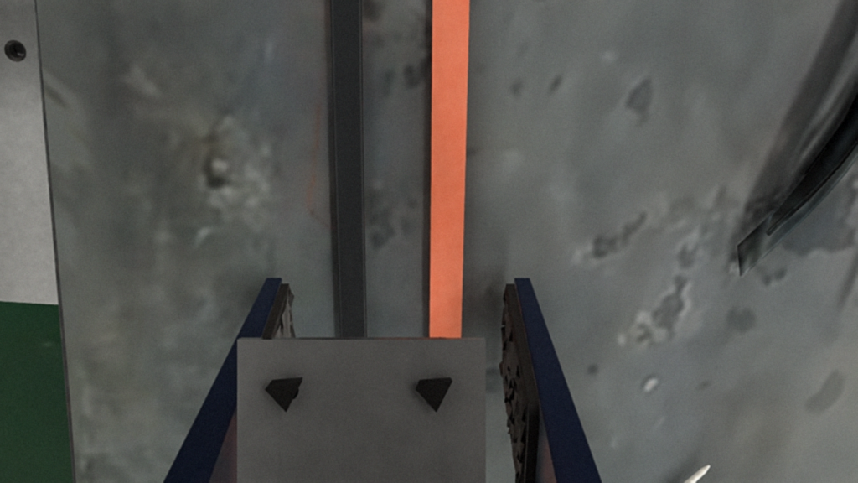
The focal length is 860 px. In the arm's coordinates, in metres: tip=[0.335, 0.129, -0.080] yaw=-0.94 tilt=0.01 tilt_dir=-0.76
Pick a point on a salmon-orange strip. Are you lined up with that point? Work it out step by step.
Salmon-orange strip: at (449, 288)
Where the gripper would land: (399, 307)
Offset right in the image ≈ 0.013 m
Offset up in the image ≈ 0.007 m
Image right, in the arm's axes = (cos(yaw), sin(yaw)) = (cos(-0.94), sin(-0.94)) = (0.590, -0.808)
Image up, in the arm's axes = (-sin(yaw), cos(yaw)) = (0.808, 0.590)
Move = offset right × image right + offset up × image up = 0.013 × (0.590, -0.808) + 0.007 × (0.808, 0.590) = (0.013, -0.006) m
Target = tip + move = (0.335, 0.129) + (0.013, -0.006) = (0.348, 0.123) m
Distance to move = √(0.013² + (-0.006)²) = 0.014 m
Lined up (within 0.02 m)? 0.014 < 0.02, so yes
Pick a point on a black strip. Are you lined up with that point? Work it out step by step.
Black strip: at (348, 70)
Where the gripper would land: (399, 307)
Offset right in the image ≈ -0.010 m
Offset up in the image ≈ 0.061 m
Image right, in the arm's axes = (cos(yaw), sin(yaw)) = (cos(-0.94), sin(-0.94)) = (0.590, -0.808)
Image up, in the arm's axes = (-sin(yaw), cos(yaw)) = (0.808, 0.590)
Move = offset right × image right + offset up × image up = -0.010 × (0.590, -0.808) + 0.061 × (0.808, 0.590) = (0.043, 0.044) m
Target = tip + move = (0.335, 0.129) + (0.043, 0.044) = (0.378, 0.173) m
Distance to move = √(0.043² + 0.044²) = 0.062 m
Lined up (within 0.02 m)? 0.062 ≥ 0.02, so no
